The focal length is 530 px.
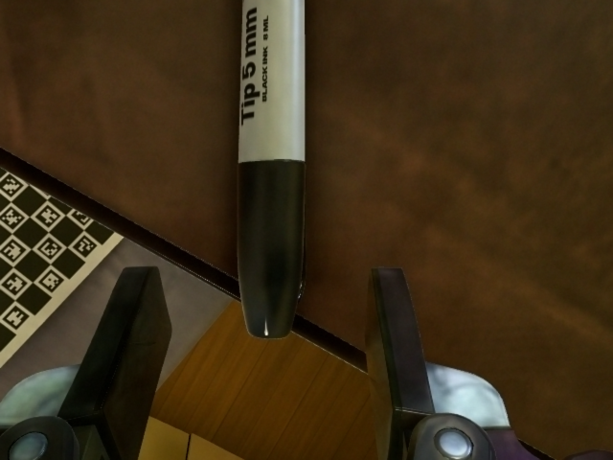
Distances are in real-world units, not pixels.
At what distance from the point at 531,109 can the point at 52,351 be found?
17.60 inches

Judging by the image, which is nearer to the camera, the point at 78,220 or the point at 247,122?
the point at 247,122

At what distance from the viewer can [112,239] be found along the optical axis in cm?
45.2

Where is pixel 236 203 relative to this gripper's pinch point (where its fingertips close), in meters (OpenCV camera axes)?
(-0.013, -0.023, 0.042)

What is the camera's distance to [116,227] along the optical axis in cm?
17.2

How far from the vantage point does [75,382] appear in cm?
8.7

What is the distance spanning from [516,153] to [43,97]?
0.15m

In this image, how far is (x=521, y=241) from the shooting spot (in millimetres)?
164

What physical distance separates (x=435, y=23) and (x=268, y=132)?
2.51 inches

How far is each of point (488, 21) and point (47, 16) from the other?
0.438 ft

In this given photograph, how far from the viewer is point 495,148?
6.39 inches

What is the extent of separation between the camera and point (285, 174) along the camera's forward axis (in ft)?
0.47

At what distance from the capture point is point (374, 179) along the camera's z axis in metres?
0.16

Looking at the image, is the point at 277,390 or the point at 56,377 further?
the point at 277,390

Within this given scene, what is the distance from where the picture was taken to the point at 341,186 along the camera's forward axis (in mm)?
163

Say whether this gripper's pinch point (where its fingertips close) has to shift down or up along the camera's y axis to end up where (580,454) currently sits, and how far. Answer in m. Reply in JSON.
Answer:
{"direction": "down", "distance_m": 0.017}

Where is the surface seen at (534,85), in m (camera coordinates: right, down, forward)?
(0.070, -0.044, 0.161)

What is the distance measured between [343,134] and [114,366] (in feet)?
0.33

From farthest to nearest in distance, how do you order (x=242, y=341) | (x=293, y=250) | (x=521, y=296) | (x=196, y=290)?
(x=242, y=341) → (x=196, y=290) → (x=521, y=296) → (x=293, y=250)

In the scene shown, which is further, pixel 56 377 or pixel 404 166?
pixel 404 166

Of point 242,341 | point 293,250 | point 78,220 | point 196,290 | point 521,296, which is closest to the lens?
point 293,250

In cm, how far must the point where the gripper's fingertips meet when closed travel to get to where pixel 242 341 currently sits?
88.3

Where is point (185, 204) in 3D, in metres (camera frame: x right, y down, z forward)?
(-0.037, -0.008, 0.163)

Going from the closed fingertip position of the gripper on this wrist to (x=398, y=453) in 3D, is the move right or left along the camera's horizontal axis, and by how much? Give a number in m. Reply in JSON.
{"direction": "right", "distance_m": 0.025}

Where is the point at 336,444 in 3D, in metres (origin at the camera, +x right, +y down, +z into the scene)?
(0.059, 0.418, 1.028)

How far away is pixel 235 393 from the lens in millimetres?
986

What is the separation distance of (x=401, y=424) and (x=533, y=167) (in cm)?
10.9
